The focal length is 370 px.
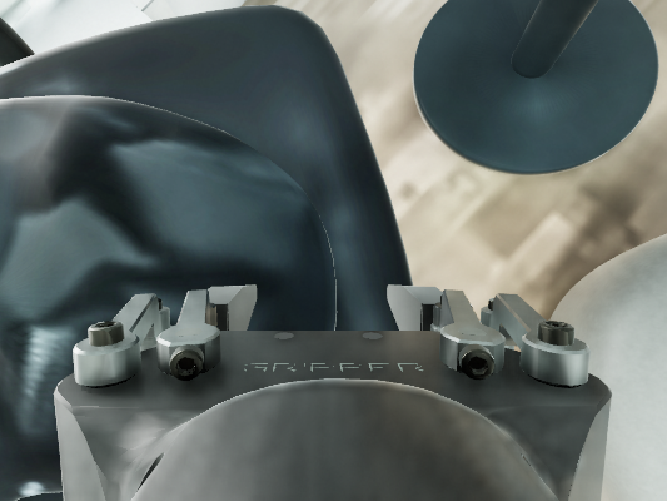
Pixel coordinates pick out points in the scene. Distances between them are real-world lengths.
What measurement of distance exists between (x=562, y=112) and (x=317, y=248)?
672 millimetres

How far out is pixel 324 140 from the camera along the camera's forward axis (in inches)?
11.59

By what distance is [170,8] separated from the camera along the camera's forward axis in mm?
764

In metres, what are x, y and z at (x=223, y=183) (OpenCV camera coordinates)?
(-0.084, -0.051, 0.282)

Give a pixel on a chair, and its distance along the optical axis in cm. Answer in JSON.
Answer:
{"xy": [283, 89], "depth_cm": 30.6}

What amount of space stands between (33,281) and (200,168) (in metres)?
0.150

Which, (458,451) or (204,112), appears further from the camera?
(204,112)

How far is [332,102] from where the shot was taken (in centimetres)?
30.1

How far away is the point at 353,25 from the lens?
84.5cm

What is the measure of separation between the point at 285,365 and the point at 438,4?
973 mm

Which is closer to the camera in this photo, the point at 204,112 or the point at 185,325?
the point at 185,325

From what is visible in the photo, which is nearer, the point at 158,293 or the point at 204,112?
the point at 158,293

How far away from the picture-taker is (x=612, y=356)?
1.494ft

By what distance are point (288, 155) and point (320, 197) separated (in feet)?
0.144

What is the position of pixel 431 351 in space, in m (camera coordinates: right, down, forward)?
(0.020, 0.021, 0.077)

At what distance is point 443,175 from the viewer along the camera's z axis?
29.82 inches

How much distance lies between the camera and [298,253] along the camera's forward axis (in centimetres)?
27.2

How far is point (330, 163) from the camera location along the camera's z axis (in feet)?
0.954
